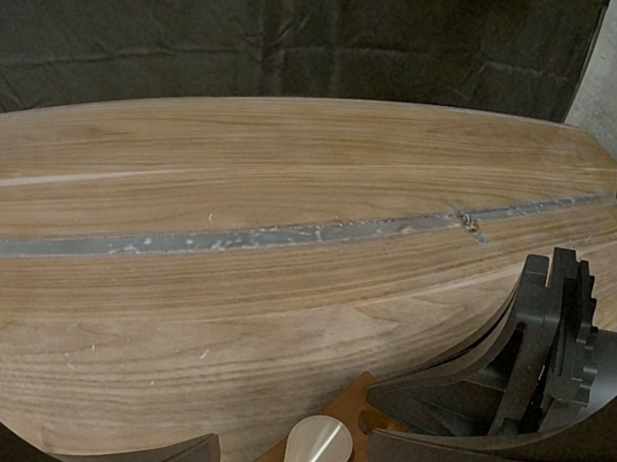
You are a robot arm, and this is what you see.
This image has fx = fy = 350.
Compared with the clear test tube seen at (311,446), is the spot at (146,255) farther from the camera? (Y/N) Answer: Y
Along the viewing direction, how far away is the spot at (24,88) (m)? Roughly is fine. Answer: 0.36 meters
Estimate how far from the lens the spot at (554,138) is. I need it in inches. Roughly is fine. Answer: 24 inches
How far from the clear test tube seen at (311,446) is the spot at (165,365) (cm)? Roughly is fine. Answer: 15 centimeters
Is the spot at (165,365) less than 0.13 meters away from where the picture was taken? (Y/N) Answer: N
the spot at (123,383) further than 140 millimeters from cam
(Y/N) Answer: Y
